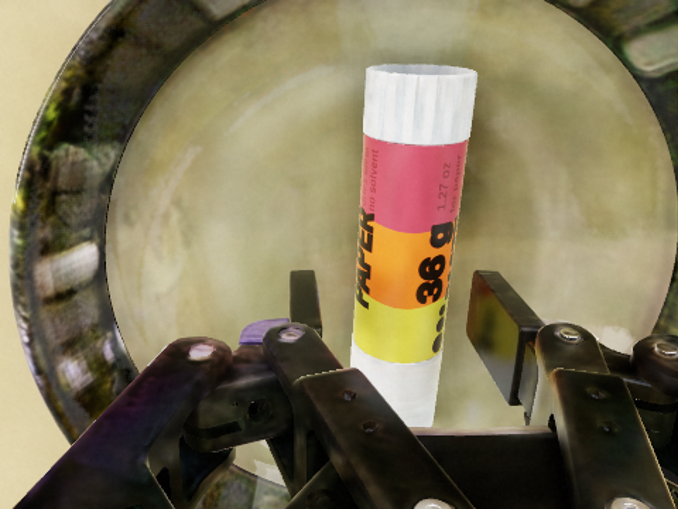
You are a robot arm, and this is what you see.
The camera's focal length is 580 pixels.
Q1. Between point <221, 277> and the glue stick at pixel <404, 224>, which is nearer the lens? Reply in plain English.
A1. Closer: the glue stick at pixel <404, 224>

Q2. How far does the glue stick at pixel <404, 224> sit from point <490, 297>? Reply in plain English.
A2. About 3.0 centimetres apart.

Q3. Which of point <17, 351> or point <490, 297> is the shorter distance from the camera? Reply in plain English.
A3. The closer one is point <490, 297>.

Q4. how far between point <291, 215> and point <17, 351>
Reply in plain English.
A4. Looks like 11.6 centimetres.

